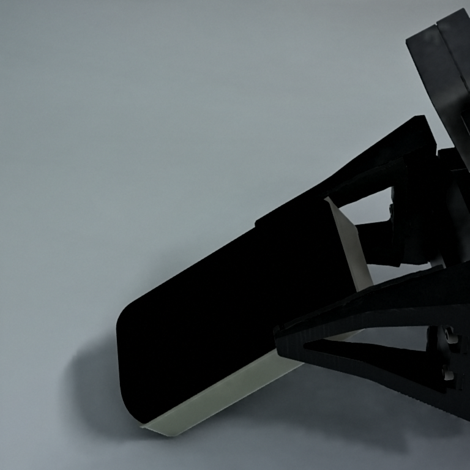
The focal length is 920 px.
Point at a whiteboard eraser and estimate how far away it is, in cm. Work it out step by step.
Pixel: (231, 298)
Endpoints: (121, 391), (360, 245)
Size in pixels = √((360 − 121)² + (391 − 245)²) = 280 px
Real size ≈ 11.1 cm
Depth = focal length × real size / size in pixels = 920 × 11.1 / 280 = 36.5 cm
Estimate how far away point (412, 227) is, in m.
0.397
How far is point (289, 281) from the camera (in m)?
0.342
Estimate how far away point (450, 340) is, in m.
0.324
